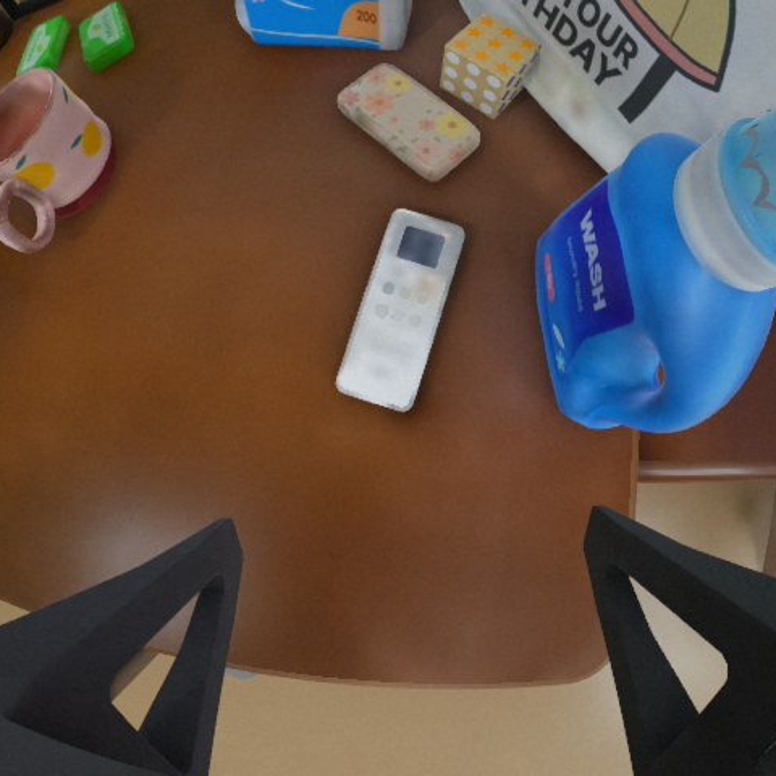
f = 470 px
The pink mug at (42, 143) is positioned to the gripper's left.
Of the blue detergent bottle at (641, 293) and the beige patterned case at (434, 149), the one with less distance to the fingertips is the blue detergent bottle.
In this image, the white remote control at (377, 340) sits on the gripper's left.
